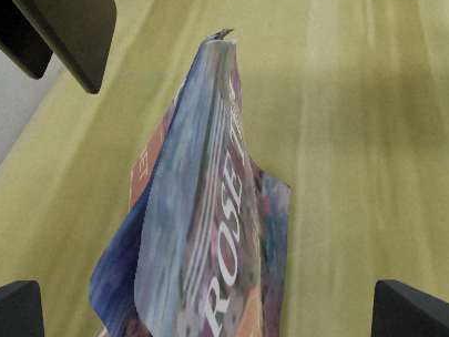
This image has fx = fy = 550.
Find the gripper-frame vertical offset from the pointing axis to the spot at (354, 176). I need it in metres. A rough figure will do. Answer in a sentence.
The up/down move of the end effector in its own frame that lines it up with the spot at (354, 176) is 0.08 m down.
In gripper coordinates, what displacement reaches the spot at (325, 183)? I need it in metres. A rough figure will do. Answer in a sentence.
Move 0.06 m to the right, 0.08 m down and 0.23 m forward.
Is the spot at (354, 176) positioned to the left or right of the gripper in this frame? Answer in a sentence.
The answer is right.
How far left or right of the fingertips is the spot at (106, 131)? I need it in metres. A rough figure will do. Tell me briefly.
0.07 m to the left, more or less.
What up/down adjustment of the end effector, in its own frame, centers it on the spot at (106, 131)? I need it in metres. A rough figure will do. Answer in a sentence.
The up/down offset of the spot at (106, 131) from the tool axis, in the gripper's own frame, is 0.06 m down.
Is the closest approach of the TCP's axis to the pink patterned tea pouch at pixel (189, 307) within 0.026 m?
nope
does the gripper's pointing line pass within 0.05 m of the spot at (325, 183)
nope
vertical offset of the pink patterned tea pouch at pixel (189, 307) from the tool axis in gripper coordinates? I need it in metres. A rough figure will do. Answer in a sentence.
Move 0.04 m down.
